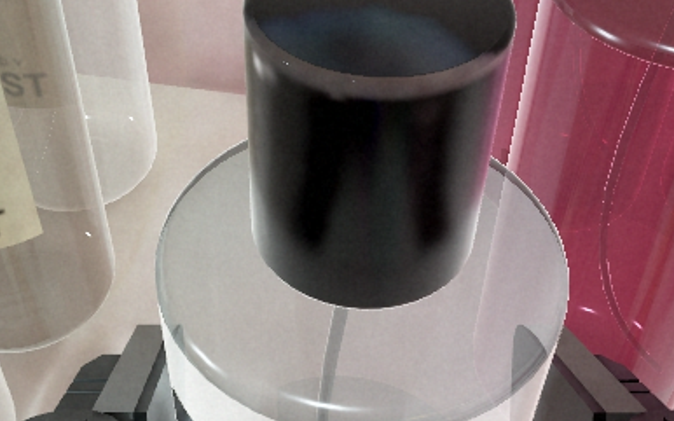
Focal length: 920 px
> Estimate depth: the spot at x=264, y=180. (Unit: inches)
I'd estimate 4.0 inches.
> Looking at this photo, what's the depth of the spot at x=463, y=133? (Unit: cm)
The camera is 9.3 centimeters from the spot at x=463, y=133.
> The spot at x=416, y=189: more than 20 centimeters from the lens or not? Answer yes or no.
no
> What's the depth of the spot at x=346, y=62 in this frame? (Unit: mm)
Approximately 87 millimeters.
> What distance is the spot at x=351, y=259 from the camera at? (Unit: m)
About 0.102 meters from the camera.
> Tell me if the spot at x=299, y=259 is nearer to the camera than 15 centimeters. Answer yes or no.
yes
